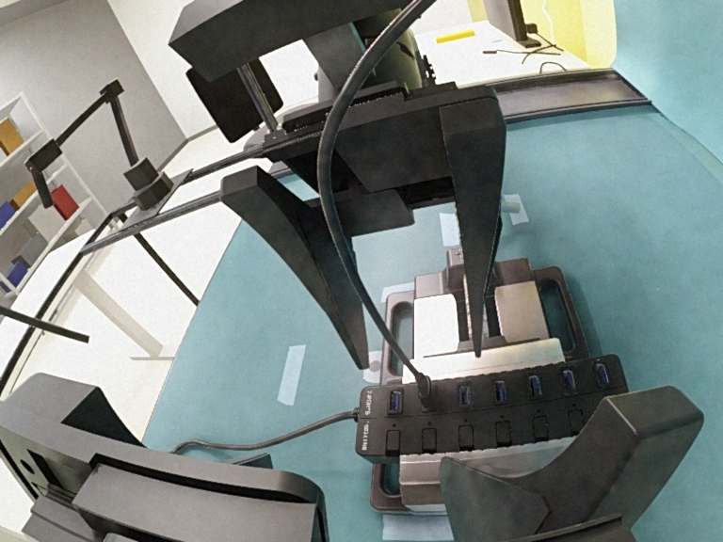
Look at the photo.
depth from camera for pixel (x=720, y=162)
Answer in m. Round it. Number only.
0.29
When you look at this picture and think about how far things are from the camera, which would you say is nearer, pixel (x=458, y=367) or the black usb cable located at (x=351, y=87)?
black usb cable located at (x=351, y=87)
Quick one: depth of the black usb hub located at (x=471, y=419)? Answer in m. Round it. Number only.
0.18
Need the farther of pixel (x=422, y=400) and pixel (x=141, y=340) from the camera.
pixel (x=141, y=340)
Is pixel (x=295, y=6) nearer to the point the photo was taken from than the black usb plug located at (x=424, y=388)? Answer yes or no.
Yes.
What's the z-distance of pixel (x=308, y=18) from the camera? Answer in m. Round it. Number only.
0.10
